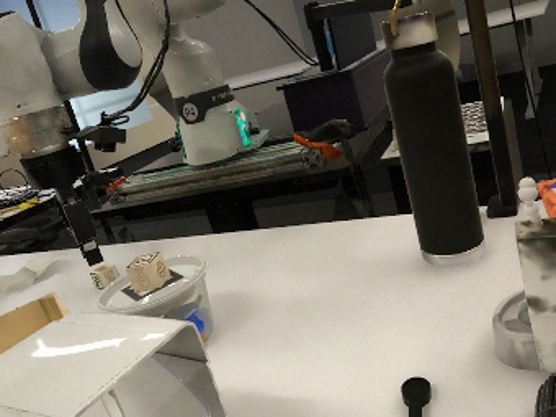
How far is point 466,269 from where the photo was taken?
576mm

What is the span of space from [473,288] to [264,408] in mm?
237

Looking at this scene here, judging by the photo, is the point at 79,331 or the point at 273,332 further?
the point at 273,332

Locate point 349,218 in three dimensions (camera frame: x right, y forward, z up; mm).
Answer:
(146, 1089, -20)

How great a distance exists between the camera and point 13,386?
0.32 m

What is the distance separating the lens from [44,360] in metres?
0.34

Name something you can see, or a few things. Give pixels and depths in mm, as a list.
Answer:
- black water bottle (455, 234): 573 mm

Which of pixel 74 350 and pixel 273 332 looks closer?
pixel 74 350

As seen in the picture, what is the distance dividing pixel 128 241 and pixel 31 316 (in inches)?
23.52

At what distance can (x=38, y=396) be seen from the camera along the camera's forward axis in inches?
11.90

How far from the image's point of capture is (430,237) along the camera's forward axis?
58.7 cm

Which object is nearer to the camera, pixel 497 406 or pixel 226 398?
pixel 497 406

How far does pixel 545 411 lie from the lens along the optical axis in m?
0.32

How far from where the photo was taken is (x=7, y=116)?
757 mm

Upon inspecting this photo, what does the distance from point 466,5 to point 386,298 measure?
0.34 m

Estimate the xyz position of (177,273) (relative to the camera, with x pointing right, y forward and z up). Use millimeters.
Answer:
(-107, 613, -72)

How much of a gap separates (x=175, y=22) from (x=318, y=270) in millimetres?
661

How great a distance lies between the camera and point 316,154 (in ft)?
3.44
